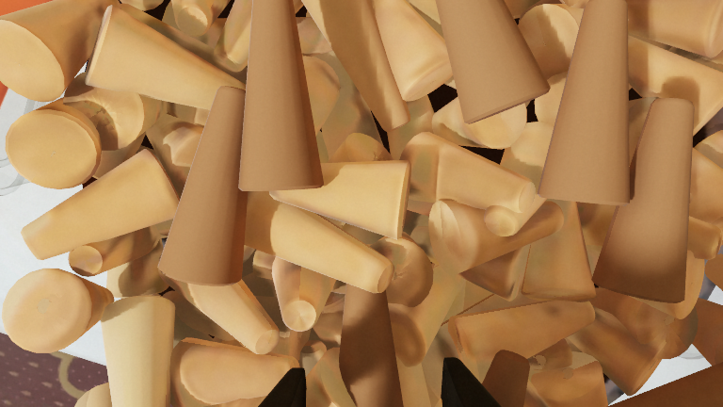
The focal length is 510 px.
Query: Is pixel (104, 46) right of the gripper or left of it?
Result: Left.
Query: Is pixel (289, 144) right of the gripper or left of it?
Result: Left.
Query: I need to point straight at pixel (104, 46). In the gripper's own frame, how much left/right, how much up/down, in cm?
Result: The alignment correction needed for pixel (104, 46) in the gripper's own frame is 5.3 centimeters to the left and 6.8 centimeters up.
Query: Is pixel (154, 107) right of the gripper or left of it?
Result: Left.
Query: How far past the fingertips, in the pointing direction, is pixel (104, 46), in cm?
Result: 1.8 centimeters along the approach axis.
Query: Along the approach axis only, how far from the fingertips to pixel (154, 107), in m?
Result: 0.033 meters along the approach axis.
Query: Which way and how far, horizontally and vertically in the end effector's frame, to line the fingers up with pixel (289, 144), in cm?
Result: It's 1.7 centimeters to the left and 5.1 centimeters up.
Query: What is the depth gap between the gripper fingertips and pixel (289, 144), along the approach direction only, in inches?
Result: About 0.4 inches.
